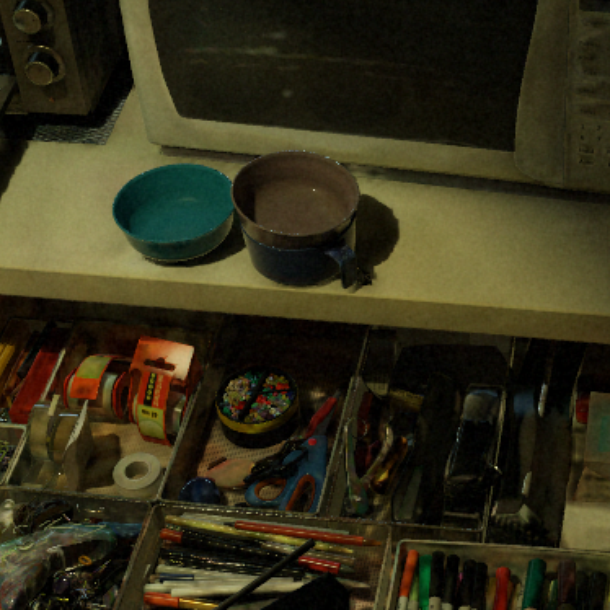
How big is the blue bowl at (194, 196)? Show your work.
Real size ≈ 11.5 cm
Opposite edges: (112, 212), (233, 212)
Size in the image = 233 - 112 = 121 px
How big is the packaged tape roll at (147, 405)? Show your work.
Real size ≈ 10.6 cm
Opposite edges: (143, 439), (175, 342)
Size in the image = sqrt((175 - 143)^2 + (439 - 342)^2) = 102 px
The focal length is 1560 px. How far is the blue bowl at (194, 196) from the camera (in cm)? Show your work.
Depth = focal length * real size / size in the image = 1560 * 11.5 / 121 = 148.3 cm
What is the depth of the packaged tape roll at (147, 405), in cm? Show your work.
Depth = focal length * real size / size in the image = 1560 * 10.6 / 102 = 162.1 cm
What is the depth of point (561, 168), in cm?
147.6
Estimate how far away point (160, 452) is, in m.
1.57
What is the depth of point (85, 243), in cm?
149.9
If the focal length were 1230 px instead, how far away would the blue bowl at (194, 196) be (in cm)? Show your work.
Depth = focal length * real size / size in the image = 1230 * 11.5 / 121 = 116.9 cm
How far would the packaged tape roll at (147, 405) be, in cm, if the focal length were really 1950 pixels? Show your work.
Depth = focal length * real size / size in the image = 1950 * 10.6 / 102 = 202.6 cm
